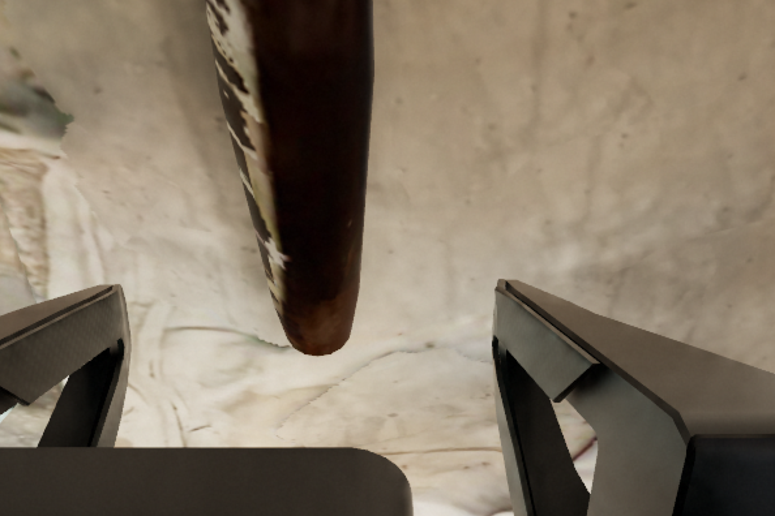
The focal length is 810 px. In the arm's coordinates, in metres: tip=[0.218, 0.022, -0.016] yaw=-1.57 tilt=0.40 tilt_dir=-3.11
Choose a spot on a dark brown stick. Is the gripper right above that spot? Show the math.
Dark brown stick: pixel (279, 115)
Spot straight below the gripper: (320, 107)
Error right in the image ≈ -0.009 m
Error up in the image ≈ -0.002 m
Image right, in the arm's axes = (cos(yaw), sin(yaw)) = (cos(-1.57), sin(-1.57)) = (0.001, -1.000)
Image up, in the arm's axes = (-sin(yaw), cos(yaw)) = (1.000, 0.001)
Move = error right × image right + error up × image up = -0.009 × (0.001, -1.000) + (-0.002) × (1.000, 0.001) = (-0.002, 0.009) m
Goal = tip + move = (0.218, 0.022) + (-0.002, 0.009) = (0.216, 0.031) m
Distance to move = √((-0.002)² + 0.009²) = 0.009 m
Lined up (within 0.02 m)? 0.009 < 0.02, so yes
